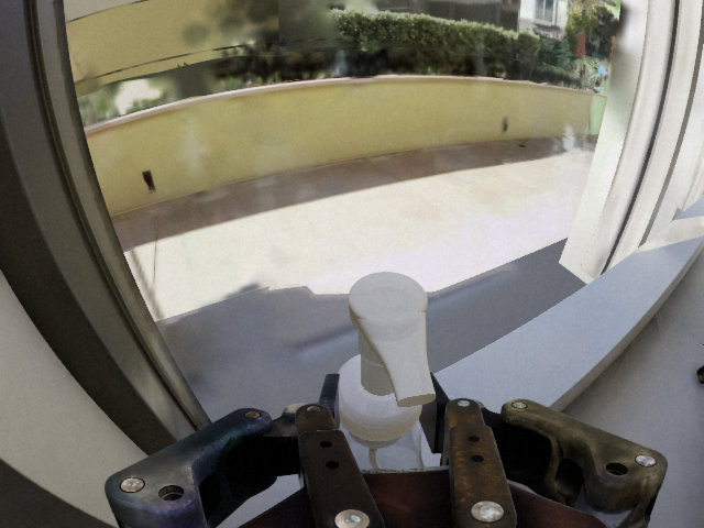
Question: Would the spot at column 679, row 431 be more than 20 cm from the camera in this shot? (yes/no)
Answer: yes

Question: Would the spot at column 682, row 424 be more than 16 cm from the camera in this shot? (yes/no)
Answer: yes

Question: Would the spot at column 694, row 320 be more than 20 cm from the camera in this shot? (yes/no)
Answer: yes

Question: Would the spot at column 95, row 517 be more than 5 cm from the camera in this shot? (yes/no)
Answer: yes

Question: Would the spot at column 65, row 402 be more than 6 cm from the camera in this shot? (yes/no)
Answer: yes

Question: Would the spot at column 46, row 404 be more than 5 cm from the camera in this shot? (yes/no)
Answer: yes

